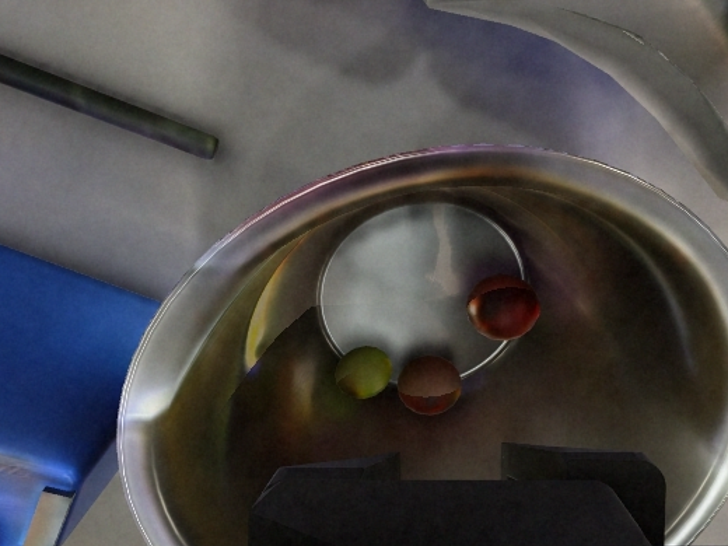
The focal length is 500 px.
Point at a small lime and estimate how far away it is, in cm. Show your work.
Location: (374, 370)
Opposite edges: (340, 387), (387, 356)
Apparent size = √((387 − 340)² + (387 − 356)²) = 56 px
True size ≈ 2.5 cm
Depth = focal length × true size / apparent size = 500 × 2.5 / 56 = 22.3 cm
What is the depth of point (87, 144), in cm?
19.2
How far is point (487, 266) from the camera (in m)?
0.231
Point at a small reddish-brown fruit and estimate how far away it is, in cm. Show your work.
Location: (416, 389)
Opposite edges: (397, 385), (462, 385)
Apparent size = 462 − 397 = 65 px
True size ≈ 2.9 cm
Depth = focal length × true size / apparent size = 500 × 2.9 / 65 = 22.3 cm
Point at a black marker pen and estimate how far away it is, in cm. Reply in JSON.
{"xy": [10, 76], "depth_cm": 17.2}
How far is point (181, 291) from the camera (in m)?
0.110
